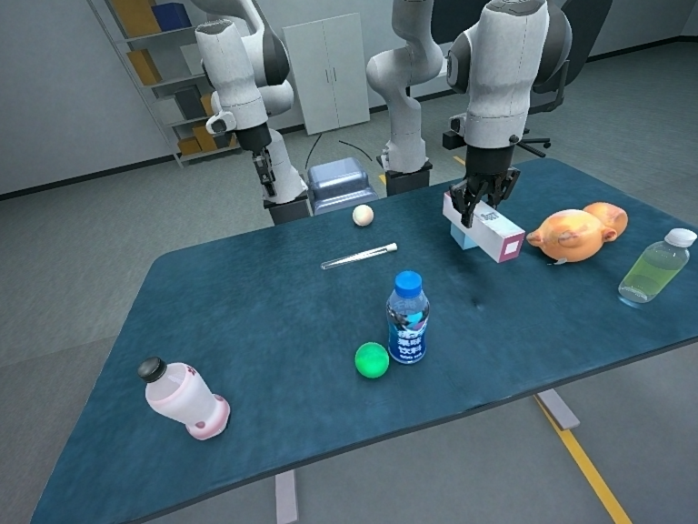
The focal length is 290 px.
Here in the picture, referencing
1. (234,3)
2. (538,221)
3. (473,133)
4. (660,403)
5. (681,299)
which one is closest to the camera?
(473,133)

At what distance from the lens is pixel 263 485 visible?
3.482ft

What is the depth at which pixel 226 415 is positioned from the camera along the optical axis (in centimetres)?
49.2

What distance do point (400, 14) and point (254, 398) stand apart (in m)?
1.01

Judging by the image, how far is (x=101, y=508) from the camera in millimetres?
443

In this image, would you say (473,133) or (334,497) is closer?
(473,133)

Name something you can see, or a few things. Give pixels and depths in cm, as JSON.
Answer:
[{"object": "blue drink bottle", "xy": [410, 312], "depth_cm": 43.1}, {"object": "empty glass test tube", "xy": [385, 250], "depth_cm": 77.6}, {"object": "white pink drink bottle", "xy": [185, 405], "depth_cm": 40.6}, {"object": "green ball", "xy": [369, 357], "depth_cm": 50.0}, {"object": "clear green bottle", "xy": [645, 269], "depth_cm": 51.7}]

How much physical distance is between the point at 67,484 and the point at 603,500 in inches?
54.60

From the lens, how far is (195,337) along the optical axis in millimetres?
670

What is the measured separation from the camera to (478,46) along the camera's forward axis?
39.5 centimetres

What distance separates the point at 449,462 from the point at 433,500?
0.13 meters

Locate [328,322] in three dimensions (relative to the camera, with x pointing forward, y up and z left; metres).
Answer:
(0.643, -0.136, 0.046)

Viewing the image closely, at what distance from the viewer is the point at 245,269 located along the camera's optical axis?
0.83m

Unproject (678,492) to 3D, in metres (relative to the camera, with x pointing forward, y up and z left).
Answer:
(0.884, -0.713, -1.019)

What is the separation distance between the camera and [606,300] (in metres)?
0.58

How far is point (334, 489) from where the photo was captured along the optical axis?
3.343 ft

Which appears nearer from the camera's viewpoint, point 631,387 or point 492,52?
point 492,52

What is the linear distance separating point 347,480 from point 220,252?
92.3 cm
